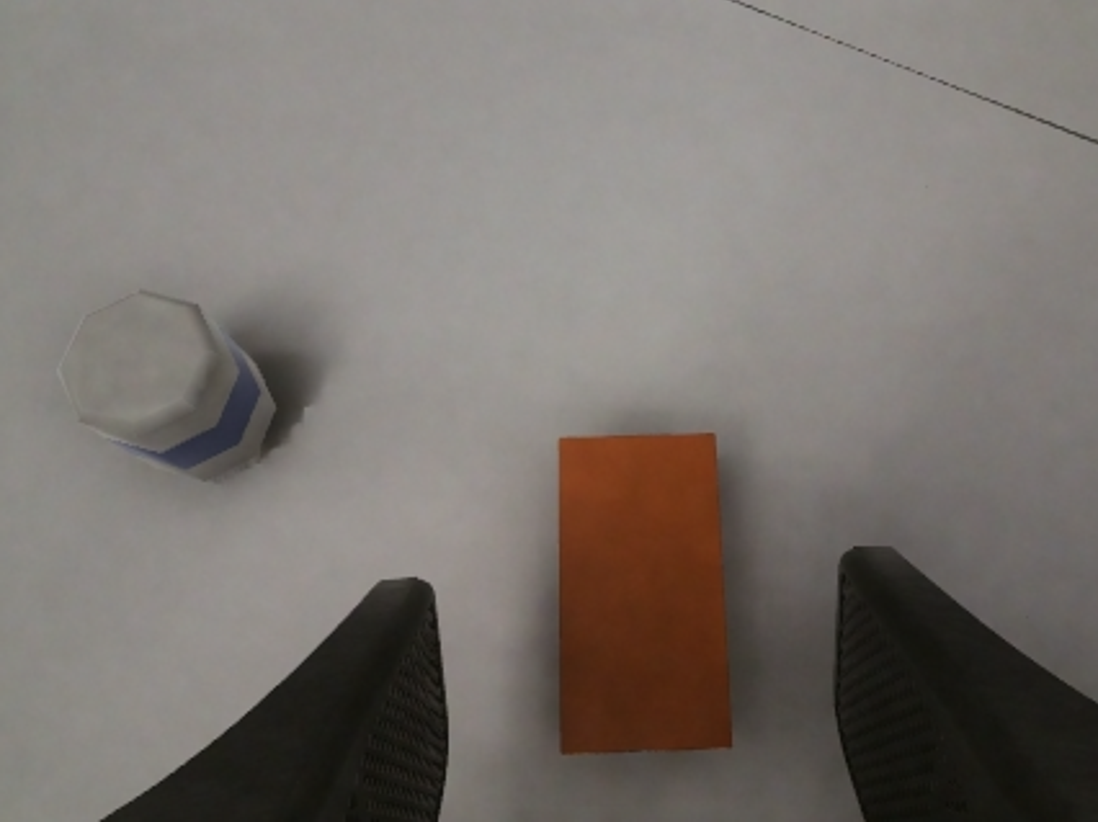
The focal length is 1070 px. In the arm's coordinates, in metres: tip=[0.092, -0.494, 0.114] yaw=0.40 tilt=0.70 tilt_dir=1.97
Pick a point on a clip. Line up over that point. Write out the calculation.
Clip: pixel (612, 684)
Going straight down, the gripper lands at: (639, 654)
Offset right in the image ≈ -0.004 m
Offset up in the image ≈ -0.004 m
Image right, in the arm's axes = (cos(yaw), sin(yaw)) = (cos(0.40), sin(0.40)) = (0.921, 0.389)
Image up, in the arm's axes = (-sin(yaw), cos(yaw)) = (-0.389, 0.921)
Move = offset right × image right + offset up × image up = -0.004 × (0.921, 0.389) + (-0.004) × (-0.389, 0.921) = (-0.002, -0.005) m
Target = tip + move = (0.092, -0.494) + (-0.002, -0.005) = (0.090, -0.499) m
Distance to move = √((-0.002)² + (-0.005)²) = 0.005 m
Lined up before moving (within 0.02 m)? 0.005 < 0.02, so yes
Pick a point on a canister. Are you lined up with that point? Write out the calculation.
Canister: pixel (189, 385)
Going straight down, the gripper lands at: (639, 654)
Offset right in the image ≈ -0.064 m
Offset up in the image ≈ 0.040 m
Image right, in the arm's axes = (cos(yaw), sin(yaw)) = (cos(0.40), sin(0.40)) = (0.921, 0.389)
Image up, in the arm's axes = (-sin(yaw), cos(yaw)) = (-0.389, 0.921)
Move = offset right × image right + offset up × image up = -0.064 × (0.921, 0.389) + 0.040 × (-0.389, 0.921) = (-0.075, 0.012) m
Target = tip + move = (0.092, -0.494) + (-0.075, 0.012) = (0.017, -0.482) m
Distance to move = √((-0.075)² + 0.012²) = 0.076 m
Lined up (within 0.02 m)? 0.076 ≥ 0.02, so no
